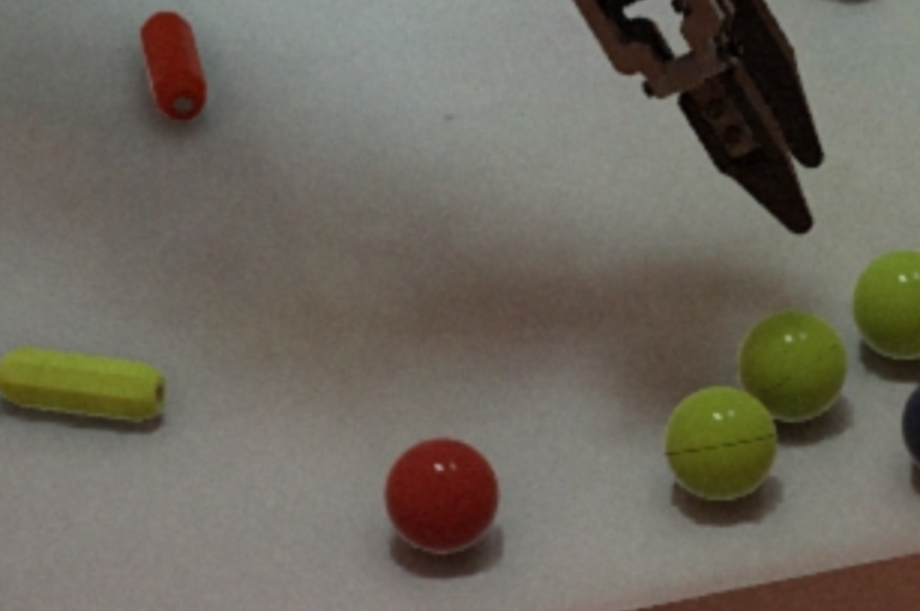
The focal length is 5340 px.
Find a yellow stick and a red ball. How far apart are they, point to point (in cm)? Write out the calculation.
Yellow stick: at (46, 384), depth: about 165.0 cm
Red ball: at (436, 501), depth: about 158.5 cm
Gap in the image plane: about 13.2 cm
Depth gap = 165.0 - 158.5 = 6.5 cm
Total distance = sqrt(gap in the image plane^2 + depth gap^2) = sqrt(13.2^2 + 6.5^2) = 14.7 cm
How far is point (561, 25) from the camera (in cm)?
184.6
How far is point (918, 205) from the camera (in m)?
1.762
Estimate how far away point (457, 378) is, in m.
1.679
